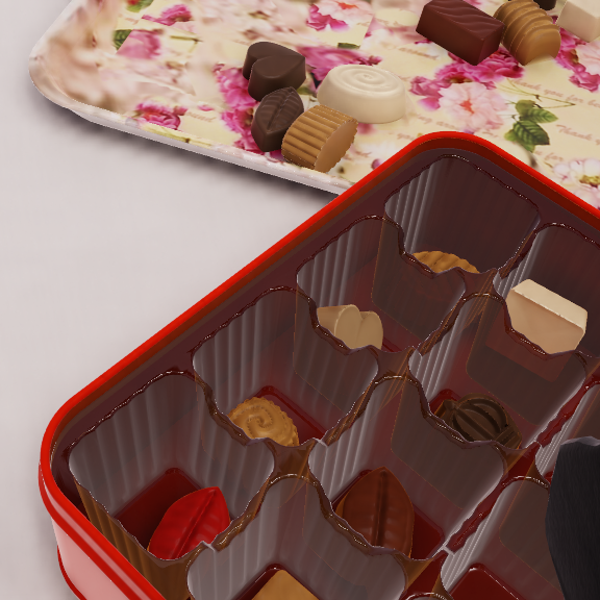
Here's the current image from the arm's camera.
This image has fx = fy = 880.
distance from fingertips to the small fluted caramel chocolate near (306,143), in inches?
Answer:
10.5
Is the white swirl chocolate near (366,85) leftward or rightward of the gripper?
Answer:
right
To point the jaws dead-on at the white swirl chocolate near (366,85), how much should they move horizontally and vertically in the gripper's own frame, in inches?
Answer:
right: 1.6 and down: 2.2
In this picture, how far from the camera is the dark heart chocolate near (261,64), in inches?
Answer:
14.8
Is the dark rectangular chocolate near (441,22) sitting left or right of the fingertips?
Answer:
right
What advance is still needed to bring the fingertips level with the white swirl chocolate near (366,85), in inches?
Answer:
11.8
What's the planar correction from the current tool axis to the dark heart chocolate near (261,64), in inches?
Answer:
left: 0.2 and down: 1.9
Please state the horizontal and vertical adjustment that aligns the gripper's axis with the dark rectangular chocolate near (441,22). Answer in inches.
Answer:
right: 3.1 and down: 1.6
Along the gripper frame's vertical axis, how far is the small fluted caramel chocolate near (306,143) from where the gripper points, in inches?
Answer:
down: 2.6
